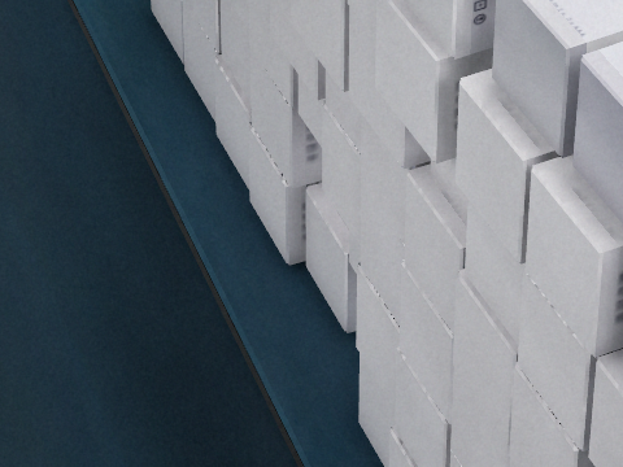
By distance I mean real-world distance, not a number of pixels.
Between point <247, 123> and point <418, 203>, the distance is 27 cm.
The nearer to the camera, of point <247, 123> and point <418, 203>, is point <418, 203>.
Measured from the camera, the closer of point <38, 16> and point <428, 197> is point <428, 197>.
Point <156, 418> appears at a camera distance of 141 cm.
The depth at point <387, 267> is 129 cm.
